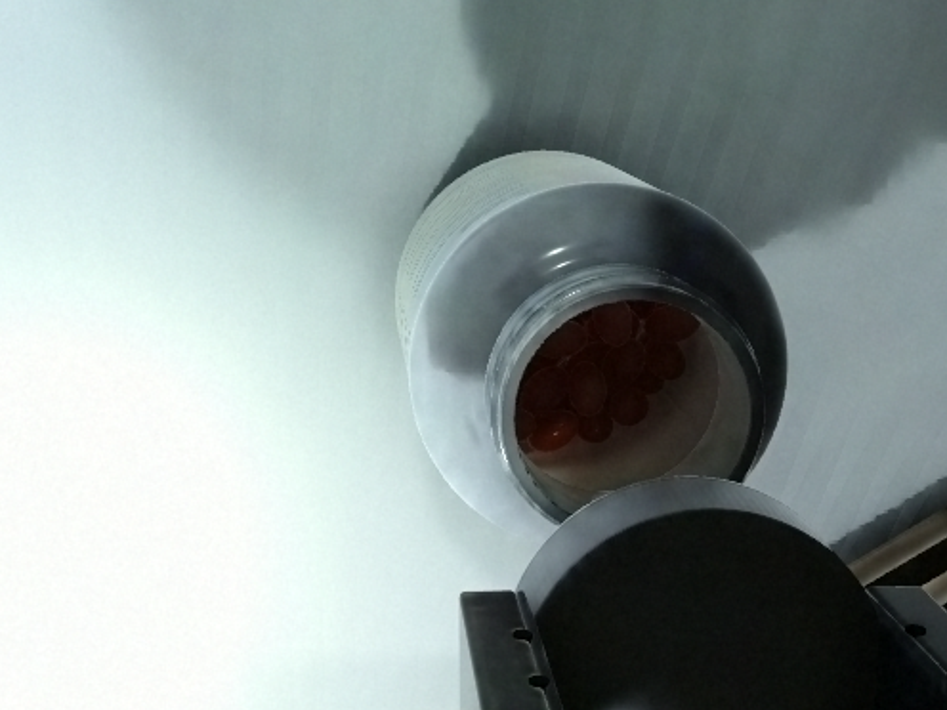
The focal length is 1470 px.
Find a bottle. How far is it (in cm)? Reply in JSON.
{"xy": [592, 369], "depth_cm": 26.7}
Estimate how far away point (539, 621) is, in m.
0.154
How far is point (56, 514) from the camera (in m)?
0.296
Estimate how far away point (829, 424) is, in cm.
29.2
